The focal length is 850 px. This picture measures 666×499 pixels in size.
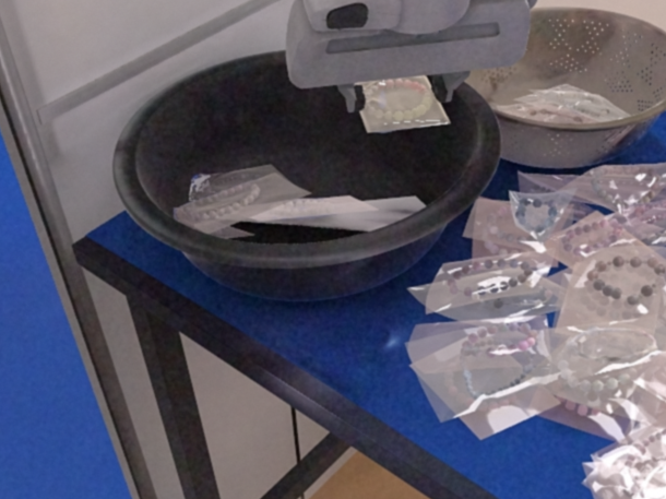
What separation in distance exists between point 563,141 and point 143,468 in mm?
662

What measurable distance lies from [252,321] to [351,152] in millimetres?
274

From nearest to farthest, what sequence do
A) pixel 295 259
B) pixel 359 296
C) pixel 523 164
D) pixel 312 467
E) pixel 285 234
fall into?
1. pixel 295 259
2. pixel 359 296
3. pixel 285 234
4. pixel 523 164
5. pixel 312 467

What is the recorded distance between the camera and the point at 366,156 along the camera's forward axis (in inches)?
37.00

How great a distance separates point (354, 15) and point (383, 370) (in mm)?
281

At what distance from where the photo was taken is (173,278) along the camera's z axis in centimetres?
80.6

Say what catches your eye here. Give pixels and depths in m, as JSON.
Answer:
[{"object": "bagged bracelet", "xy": [615, 189], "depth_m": 0.835}]

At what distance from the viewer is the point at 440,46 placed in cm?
70.8

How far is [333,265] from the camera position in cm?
70.7

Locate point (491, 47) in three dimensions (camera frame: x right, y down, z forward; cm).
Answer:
(13.0, -16.7, 72.0)

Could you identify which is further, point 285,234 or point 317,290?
point 285,234

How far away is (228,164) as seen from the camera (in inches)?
36.63

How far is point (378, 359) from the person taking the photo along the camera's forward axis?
708 mm

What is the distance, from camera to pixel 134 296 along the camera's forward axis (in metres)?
0.815

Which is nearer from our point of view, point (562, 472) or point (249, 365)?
point (562, 472)

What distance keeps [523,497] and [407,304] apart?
0.213 metres

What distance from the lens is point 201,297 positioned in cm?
78.2

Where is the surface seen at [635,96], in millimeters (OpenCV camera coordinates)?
(335, -169, 975)
